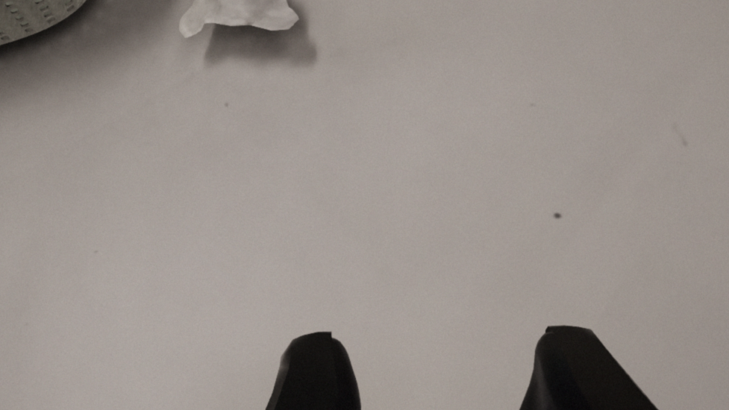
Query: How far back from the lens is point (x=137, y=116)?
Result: 34.8 centimeters
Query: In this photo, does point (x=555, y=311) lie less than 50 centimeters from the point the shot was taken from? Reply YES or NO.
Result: YES
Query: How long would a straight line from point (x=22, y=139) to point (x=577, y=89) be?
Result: 22.2 centimeters
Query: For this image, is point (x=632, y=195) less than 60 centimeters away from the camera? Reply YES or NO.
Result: YES
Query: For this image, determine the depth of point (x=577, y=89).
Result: 33.0 centimeters
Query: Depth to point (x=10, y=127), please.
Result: 35.3 centimeters
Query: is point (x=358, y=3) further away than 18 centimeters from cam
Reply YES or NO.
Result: YES
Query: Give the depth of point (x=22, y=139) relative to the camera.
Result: 35.0 centimeters
